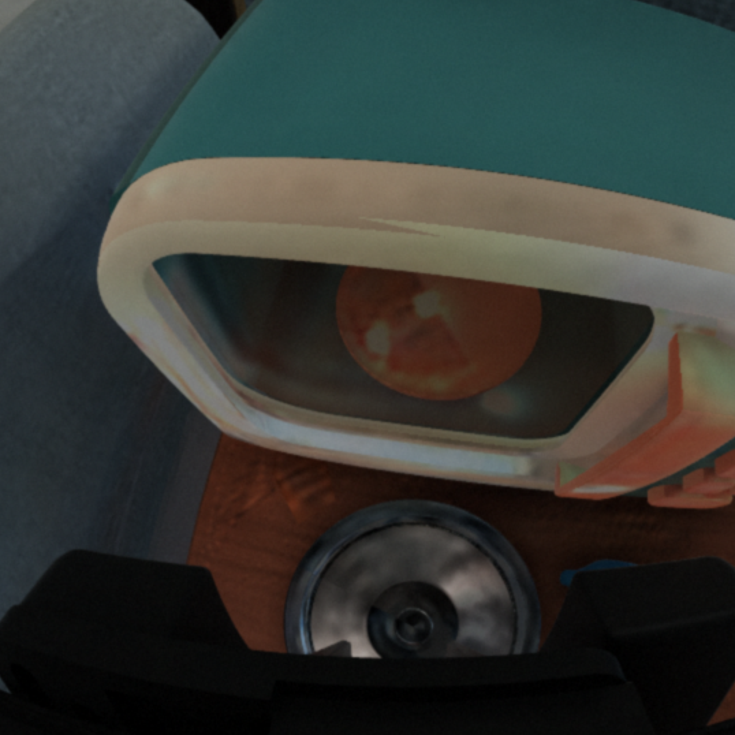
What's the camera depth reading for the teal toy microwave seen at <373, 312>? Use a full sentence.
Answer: The camera sees the teal toy microwave seen at <373, 312> at a depth of 10.8 centimeters.
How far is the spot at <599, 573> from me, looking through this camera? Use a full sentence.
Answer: The distance between the lens and the spot at <599, 573> is 4.6 centimeters.
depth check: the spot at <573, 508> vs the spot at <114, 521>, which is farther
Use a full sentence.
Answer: Of the spot at <573, 508> and the spot at <114, 521>, the more distant from the viewpoint is the spot at <114, 521>.
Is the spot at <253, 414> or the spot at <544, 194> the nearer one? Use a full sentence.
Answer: In the depth comparison of the spot at <253, 414> and the spot at <544, 194>, the closer one is the spot at <544, 194>.
